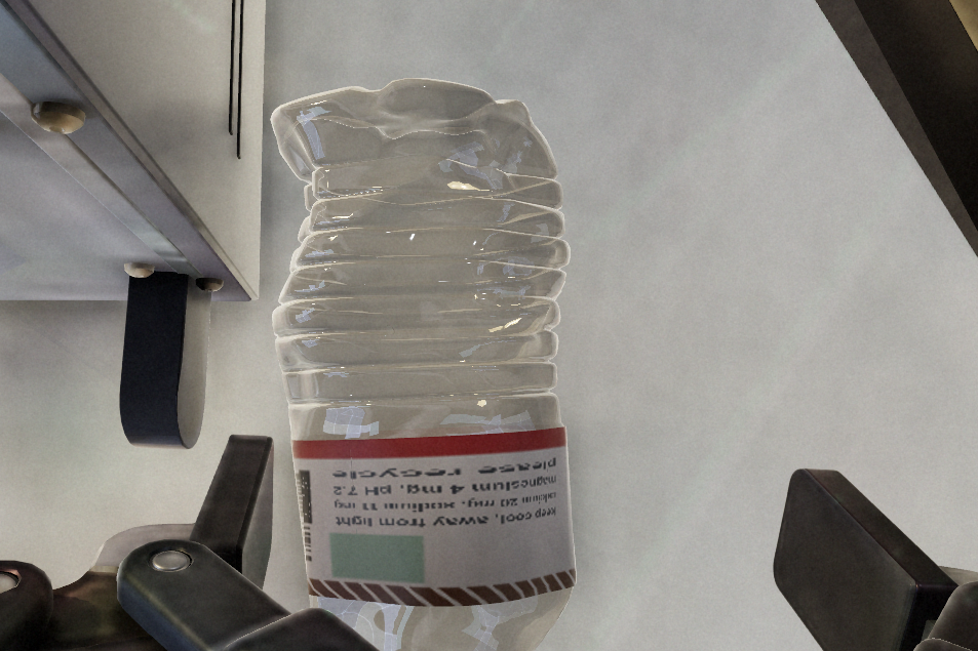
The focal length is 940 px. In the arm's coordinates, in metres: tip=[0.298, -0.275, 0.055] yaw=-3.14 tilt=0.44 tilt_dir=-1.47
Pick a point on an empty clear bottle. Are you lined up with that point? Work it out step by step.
Empty clear bottle: at (388, 364)
Where the gripper would land: (488, 471)
Error right in the picture ≈ -0.025 m
Error up in the picture ≈ 0.024 m
Picture right, in the arm's axes = (cos(yaw), sin(yaw)) = (cos(-3.14), sin(-3.14)) = (-1.000, -0.002)
Picture up, in the arm's axes = (-sin(yaw), cos(yaw)) = (0.002, -1.000)
Move = error right × picture right + error up × picture up = -0.025 × (-1.000, -0.002) + 0.024 × (0.002, -1.000) = (0.025, -0.024) m
New position = tip + move = (0.298, -0.275) + (0.025, -0.024) = (0.323, -0.299) m
Length of the move = √(0.025² + (-0.024)²) = 0.035 m
Lined up (within 0.02 m)? 0.035 ≥ 0.02, so no
